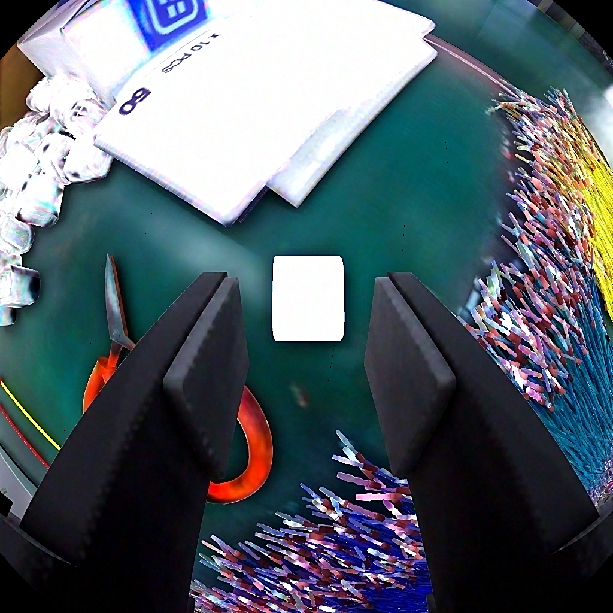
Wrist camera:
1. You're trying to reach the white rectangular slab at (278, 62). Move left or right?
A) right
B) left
B) left
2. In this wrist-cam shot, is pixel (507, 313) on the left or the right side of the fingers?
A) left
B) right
B) right
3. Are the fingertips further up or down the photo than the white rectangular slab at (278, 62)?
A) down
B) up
A) down
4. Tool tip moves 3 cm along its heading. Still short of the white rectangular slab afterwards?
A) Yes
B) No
A) Yes
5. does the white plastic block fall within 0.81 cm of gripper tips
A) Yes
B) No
B) No
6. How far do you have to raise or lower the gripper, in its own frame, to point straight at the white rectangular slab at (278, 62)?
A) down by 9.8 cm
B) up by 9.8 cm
B) up by 9.8 cm
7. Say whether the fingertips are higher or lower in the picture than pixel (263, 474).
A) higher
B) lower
A) higher
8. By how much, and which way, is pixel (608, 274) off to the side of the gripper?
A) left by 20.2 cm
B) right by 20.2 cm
B) right by 20.2 cm
